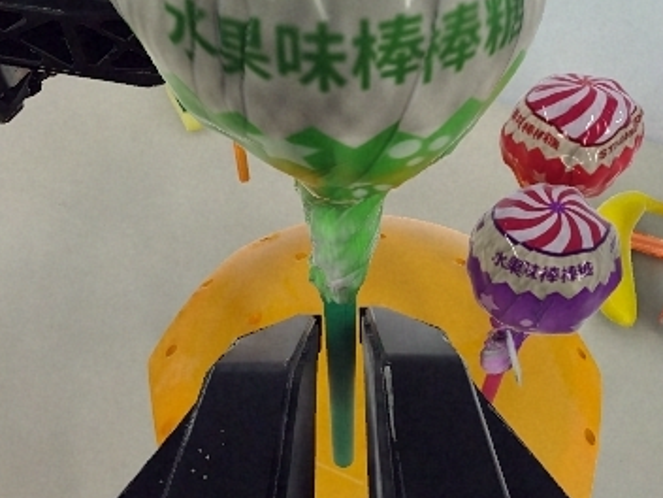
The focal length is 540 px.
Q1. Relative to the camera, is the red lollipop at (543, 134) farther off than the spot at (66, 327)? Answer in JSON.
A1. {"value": false}

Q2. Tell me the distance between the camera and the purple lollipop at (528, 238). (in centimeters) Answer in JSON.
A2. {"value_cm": 8.7}

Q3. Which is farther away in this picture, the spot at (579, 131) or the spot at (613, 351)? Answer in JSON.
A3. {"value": "spot at (613, 351)"}

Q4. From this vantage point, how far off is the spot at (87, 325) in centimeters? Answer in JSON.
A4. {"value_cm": 43.9}

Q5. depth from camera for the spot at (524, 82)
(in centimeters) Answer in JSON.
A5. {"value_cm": 65.2}

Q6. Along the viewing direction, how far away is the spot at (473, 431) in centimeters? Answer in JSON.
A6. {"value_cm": 3.7}

